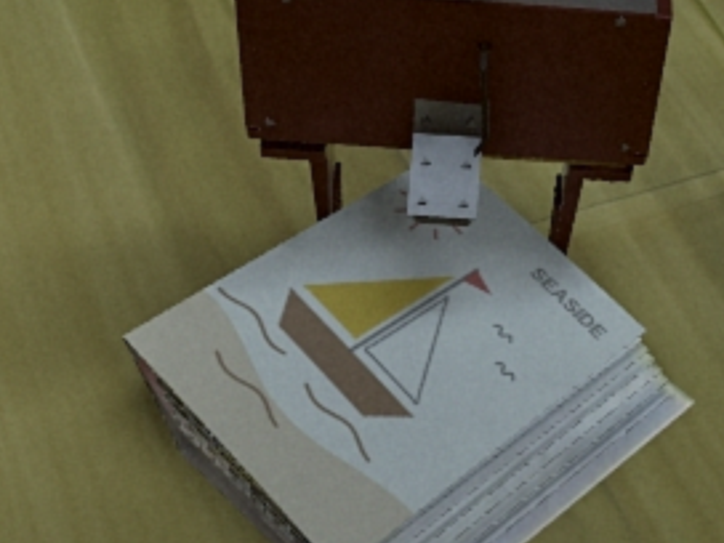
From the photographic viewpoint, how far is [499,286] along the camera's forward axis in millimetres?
737

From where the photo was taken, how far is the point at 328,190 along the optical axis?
2.431 ft

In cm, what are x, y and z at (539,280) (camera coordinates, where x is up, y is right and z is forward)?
(-0.4, 7.5, 74.1)

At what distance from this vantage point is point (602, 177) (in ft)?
2.316

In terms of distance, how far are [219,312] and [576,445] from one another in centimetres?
15.3

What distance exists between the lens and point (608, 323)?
732 millimetres

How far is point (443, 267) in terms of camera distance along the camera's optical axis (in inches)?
29.13

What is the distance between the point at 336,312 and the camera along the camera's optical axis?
0.719m

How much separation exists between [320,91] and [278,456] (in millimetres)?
141

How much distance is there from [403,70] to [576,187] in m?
0.104

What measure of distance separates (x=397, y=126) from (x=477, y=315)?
9.1cm

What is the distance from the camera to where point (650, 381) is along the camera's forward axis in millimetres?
730

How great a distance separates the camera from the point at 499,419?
0.698 meters

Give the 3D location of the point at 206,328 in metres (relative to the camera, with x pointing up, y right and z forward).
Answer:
(-0.022, -0.061, 0.706)

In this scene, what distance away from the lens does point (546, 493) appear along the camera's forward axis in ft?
2.278

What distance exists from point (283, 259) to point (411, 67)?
4.43 inches

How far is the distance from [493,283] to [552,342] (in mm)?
37

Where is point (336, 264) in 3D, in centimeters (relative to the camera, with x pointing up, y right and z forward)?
(0.3, -1.0, 73.4)
